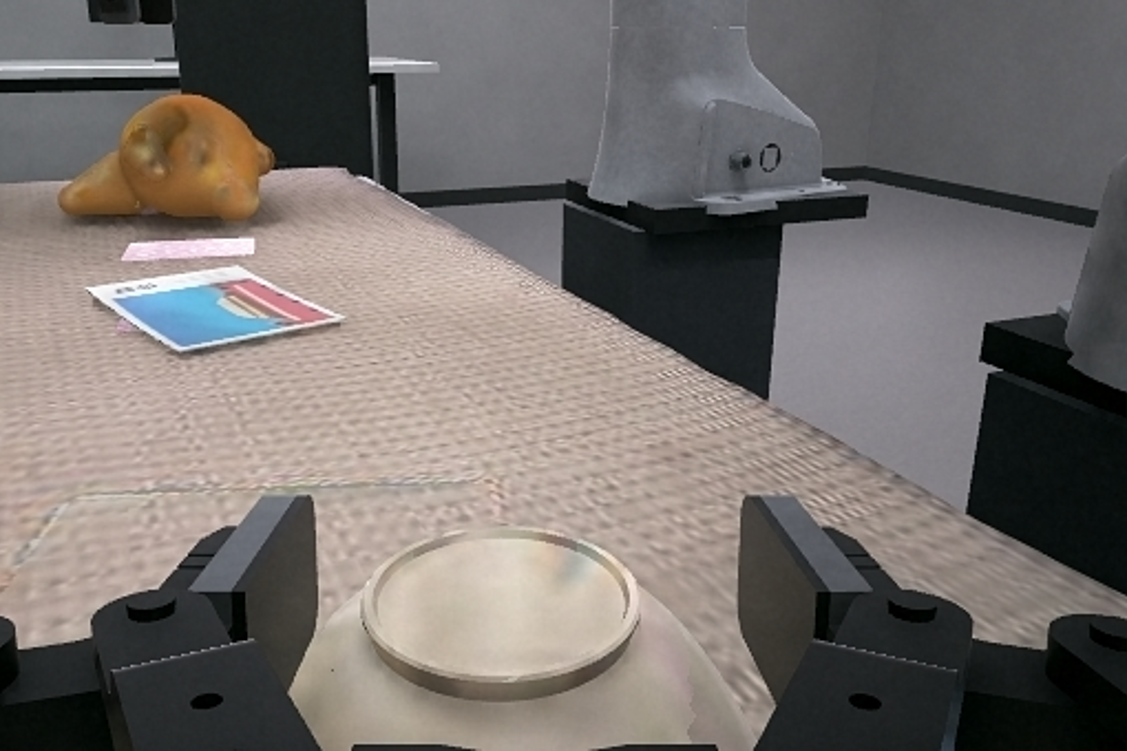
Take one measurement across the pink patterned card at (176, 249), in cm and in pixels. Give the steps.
True size ≈ 8.8 cm
Edges: (123, 252), (253, 246)
Size in the image = √((253 - 123)² + (252 - 246)²) = 130 px
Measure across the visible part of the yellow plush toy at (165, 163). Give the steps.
True size ≈ 9.2 cm
Edges: (164, 211), (168, 95)
Size in the image = √((168 - 164)² + (211 - 95)²) = 116 px
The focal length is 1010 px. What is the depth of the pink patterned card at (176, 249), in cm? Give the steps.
Depth = focal length · true size / size in the image = 1010 · 8.8 / 130 = 68.4 cm
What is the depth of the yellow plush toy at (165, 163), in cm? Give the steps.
Depth = focal length · true size / size in the image = 1010 · 9.2 / 116 = 80.1 cm
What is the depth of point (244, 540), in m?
0.13
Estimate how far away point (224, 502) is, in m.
0.34
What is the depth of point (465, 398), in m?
0.43
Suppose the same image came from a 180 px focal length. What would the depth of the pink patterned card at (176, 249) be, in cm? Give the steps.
Depth = focal length · true size / size in the image = 180 · 8.8 / 130 = 12.2 cm
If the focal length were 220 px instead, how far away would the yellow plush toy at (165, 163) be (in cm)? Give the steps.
Depth = focal length · true size / size in the image = 220 · 9.2 / 116 = 17.4 cm
